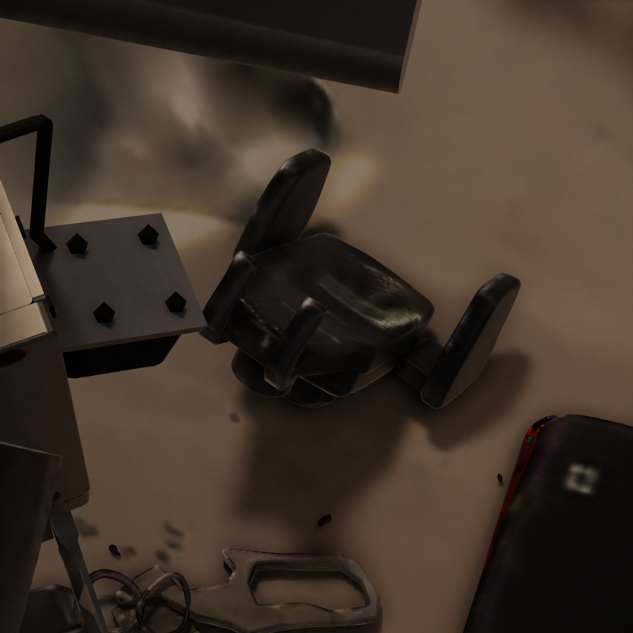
**Question:** Estimate how far from the lens the spot at pixel (24,130) is. A rough figure will do. Spell it out.
**Answer:** sixteen inches

**Question:** quick check: the spot at pixel (324,588) or the spot at pixel (55,276) closer to cam?
**Answer:** the spot at pixel (55,276)

**Question:** distance camera the spot at pixel (543,296)
A rough figure will do. Spell it out.
**Answer:** twenty-seven inches

